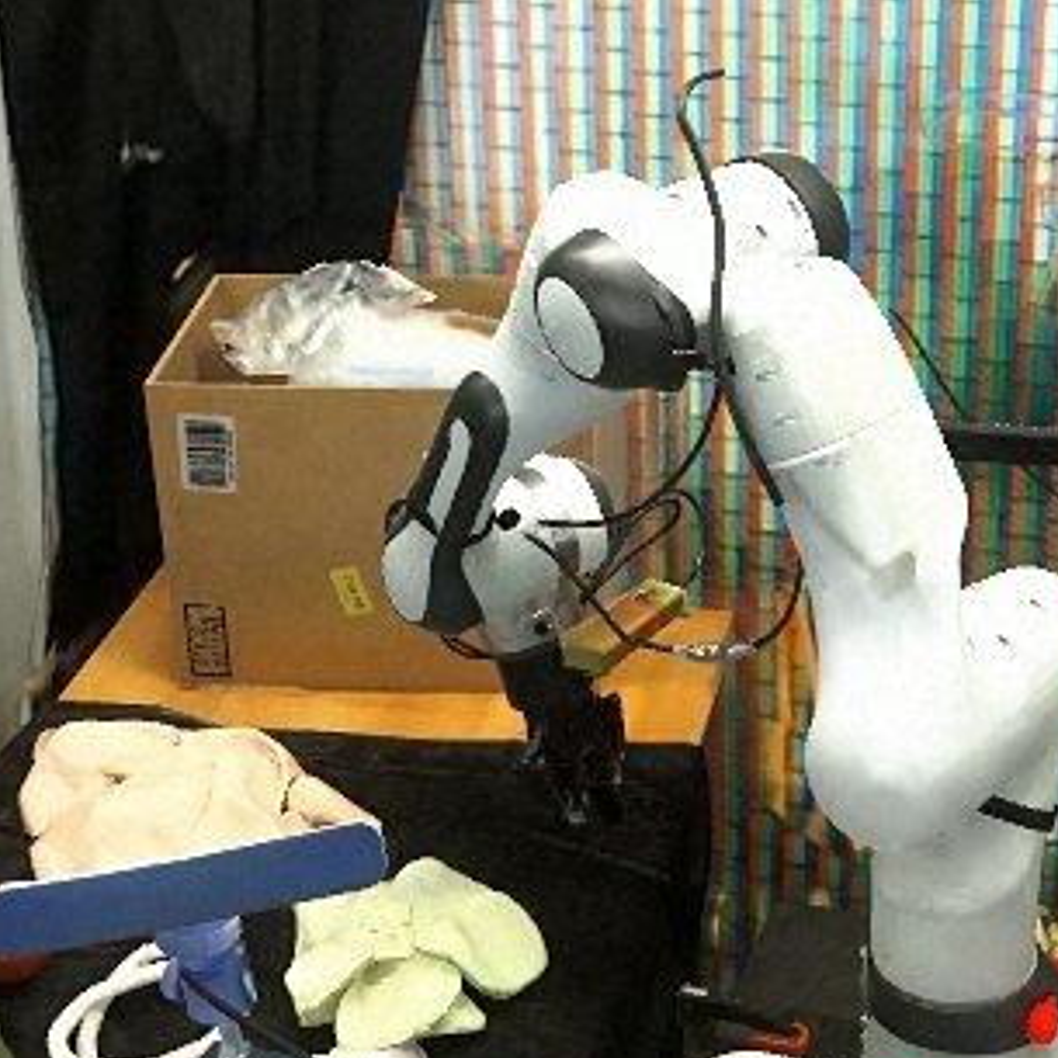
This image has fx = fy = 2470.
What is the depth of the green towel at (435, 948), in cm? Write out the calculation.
Actual span ≈ 20.1 cm
Edges: (291, 1001), (528, 915)
Apparent span = √((528 - 291)² + (1001 - 915)²) = 252 px
Distance = focal length × actual span / apparent span = 2470 × 20.1 / 252 = 197.0 cm
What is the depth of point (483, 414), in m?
1.715
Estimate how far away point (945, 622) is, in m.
1.490
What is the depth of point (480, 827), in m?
2.098
